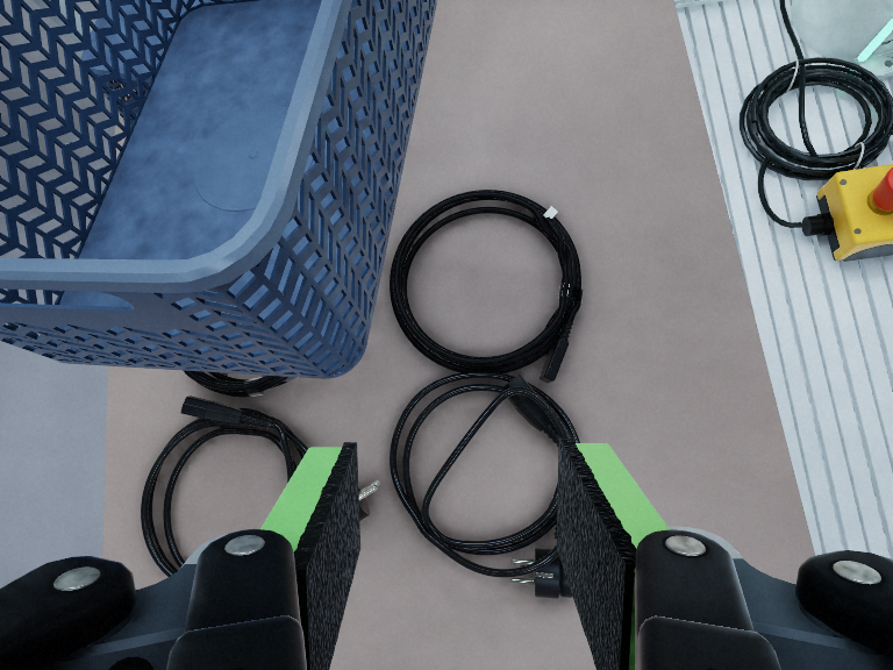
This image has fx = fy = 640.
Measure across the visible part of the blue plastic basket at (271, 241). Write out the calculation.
Real span ≈ 20.8 cm
Opposite edges: (6, 189), (398, 189)
Apparent span = 398 - 6 = 392 px
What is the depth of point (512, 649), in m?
0.503
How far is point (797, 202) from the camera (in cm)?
69.9
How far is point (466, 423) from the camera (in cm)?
55.3
